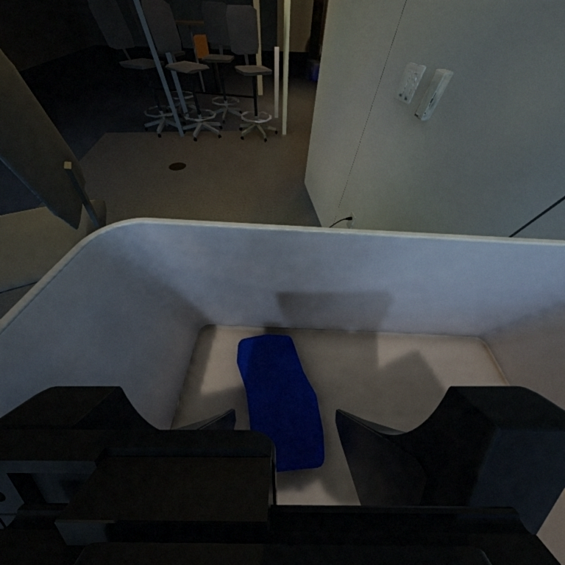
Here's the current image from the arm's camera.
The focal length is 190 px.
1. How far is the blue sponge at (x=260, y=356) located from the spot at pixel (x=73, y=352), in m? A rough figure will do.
0.13 meters
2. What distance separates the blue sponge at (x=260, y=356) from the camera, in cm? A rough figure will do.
19 centimeters
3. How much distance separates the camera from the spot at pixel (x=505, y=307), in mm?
175 millimeters
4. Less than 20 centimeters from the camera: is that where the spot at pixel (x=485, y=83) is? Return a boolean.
false
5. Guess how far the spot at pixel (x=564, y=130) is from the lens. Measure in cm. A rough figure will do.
42 centimeters
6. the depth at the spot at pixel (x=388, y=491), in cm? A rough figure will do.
7 centimeters
